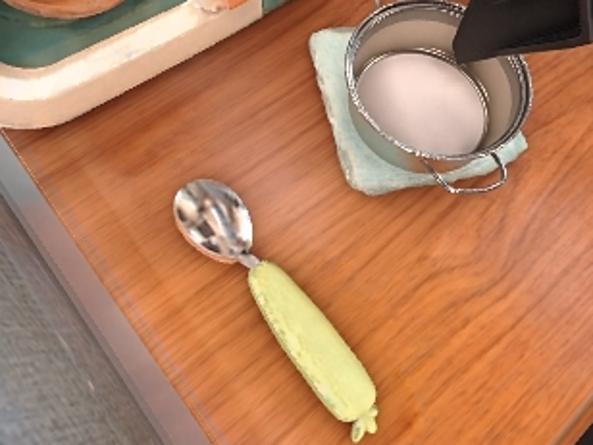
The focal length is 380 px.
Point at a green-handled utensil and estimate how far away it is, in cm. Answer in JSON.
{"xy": [351, 399], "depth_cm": 17.3}
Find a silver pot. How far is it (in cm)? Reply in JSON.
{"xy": [418, 118], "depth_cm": 22.1}
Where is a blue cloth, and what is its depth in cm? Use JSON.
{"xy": [359, 170], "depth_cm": 21.2}
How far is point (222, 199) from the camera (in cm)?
20.0
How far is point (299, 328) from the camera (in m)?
0.178
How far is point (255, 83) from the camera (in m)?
0.227
